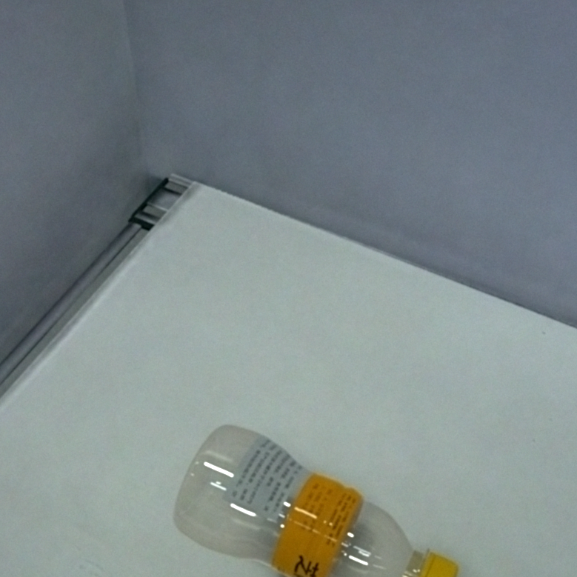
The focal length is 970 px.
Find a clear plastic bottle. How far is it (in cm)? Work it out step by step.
Position in the image: (238, 472)
Opposite edges: (282, 573), (330, 477)
Span in the image = sqrt((330 - 282)**2 + (573 - 477)**2) = 107 px
True span ~ 5.5 cm
Distance = focal length * true span / span in the image = 970 * 5.5 / 107 = 49.9 cm
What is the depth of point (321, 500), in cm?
49.0
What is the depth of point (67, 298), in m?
0.66
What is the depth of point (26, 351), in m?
0.63
